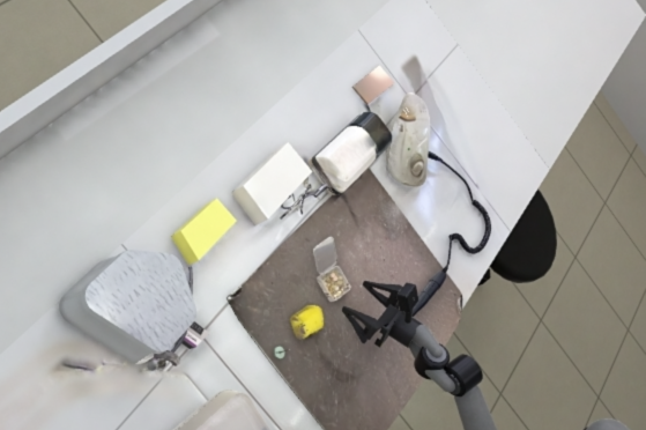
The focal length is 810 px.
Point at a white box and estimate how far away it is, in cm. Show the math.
Pixel: (280, 170)
Opposite edges: (256, 167), (286, 198)
Size in pixels = sqrt((286 - 256)^2 + (198 - 167)^2) = 43 px
Physical size ≈ 8.6 cm
Depth = focal length * physical size / size in pixels = 810 * 8.6 / 43 = 162.0 cm
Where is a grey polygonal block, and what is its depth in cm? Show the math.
Pixel: (134, 323)
Opposite edges: (97, 340), (178, 259)
Size in pixels = sqrt((178 - 97)^2 + (340 - 259)^2) = 115 px
Physical size ≈ 18.8 cm
Depth = focal length * physical size / size in pixels = 810 * 18.8 / 115 = 132.4 cm
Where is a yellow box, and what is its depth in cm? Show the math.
Pixel: (188, 235)
Opposite edges: (180, 252), (227, 209)
Size in pixels = sqrt((227 - 180)^2 + (252 - 209)^2) = 64 px
Physical size ≈ 12.2 cm
Depth = focal length * physical size / size in pixels = 810 * 12.2 / 64 = 154.4 cm
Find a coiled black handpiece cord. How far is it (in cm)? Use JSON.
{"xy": [457, 235], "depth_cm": 191.6}
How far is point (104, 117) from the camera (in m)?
1.491
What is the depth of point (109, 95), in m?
1.510
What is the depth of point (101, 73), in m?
1.288
